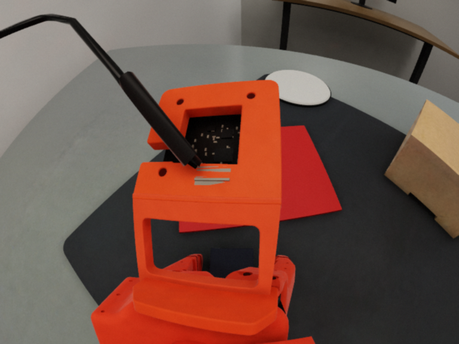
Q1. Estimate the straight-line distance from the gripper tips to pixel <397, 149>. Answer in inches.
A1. Around 10.4 inches to pixel <397, 149>.

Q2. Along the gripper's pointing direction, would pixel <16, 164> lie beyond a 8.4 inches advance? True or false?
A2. False.

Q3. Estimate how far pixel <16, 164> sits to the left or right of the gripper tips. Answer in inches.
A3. Roughly 13.5 inches to the left for pixel <16, 164>.

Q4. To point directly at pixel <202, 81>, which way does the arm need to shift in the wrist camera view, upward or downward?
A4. I'd say up.

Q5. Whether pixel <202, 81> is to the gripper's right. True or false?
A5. False.

